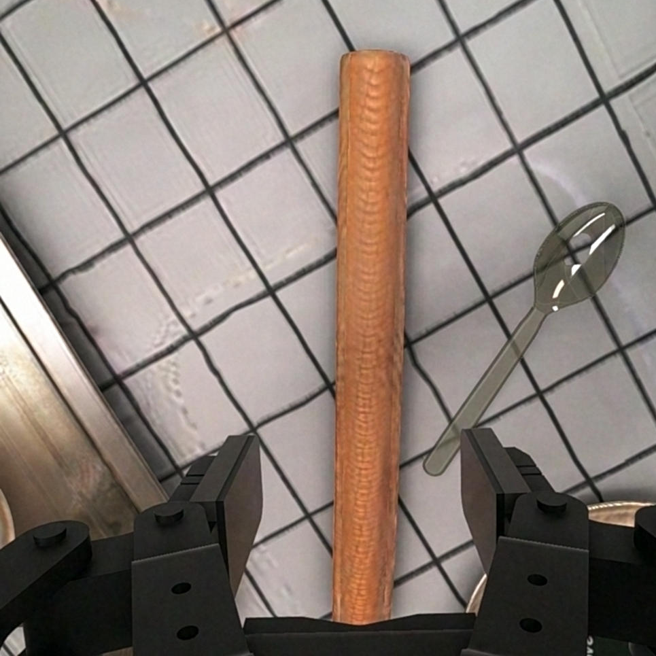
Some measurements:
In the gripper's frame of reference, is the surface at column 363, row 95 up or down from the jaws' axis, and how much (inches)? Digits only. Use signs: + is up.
4.0
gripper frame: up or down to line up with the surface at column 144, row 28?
up
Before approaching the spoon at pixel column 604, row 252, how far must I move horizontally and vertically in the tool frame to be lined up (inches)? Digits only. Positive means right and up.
[3.9, 1.8]
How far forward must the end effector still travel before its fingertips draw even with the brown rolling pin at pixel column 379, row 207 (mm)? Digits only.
88
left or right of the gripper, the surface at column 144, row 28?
left
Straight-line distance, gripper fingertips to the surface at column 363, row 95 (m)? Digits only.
0.134
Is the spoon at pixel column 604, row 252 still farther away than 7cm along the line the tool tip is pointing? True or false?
True
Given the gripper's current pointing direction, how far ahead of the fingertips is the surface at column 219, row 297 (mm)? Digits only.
113
